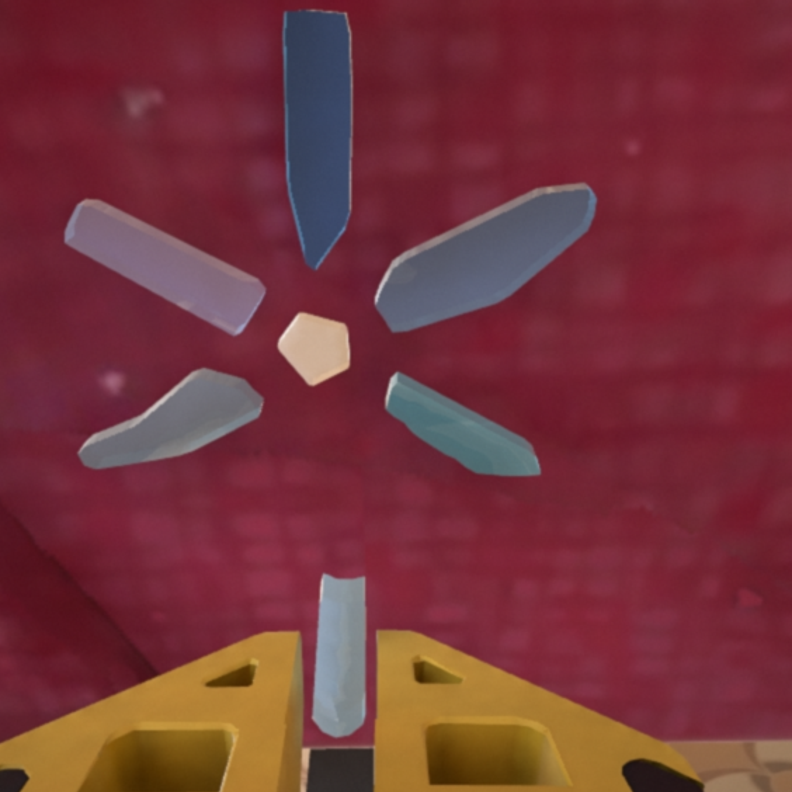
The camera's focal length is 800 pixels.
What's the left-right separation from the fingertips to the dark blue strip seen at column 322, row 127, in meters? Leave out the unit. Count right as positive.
-0.002

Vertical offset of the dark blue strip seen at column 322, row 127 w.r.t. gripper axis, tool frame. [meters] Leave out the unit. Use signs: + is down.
-0.053

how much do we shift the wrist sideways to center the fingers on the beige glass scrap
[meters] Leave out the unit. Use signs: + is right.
-0.005

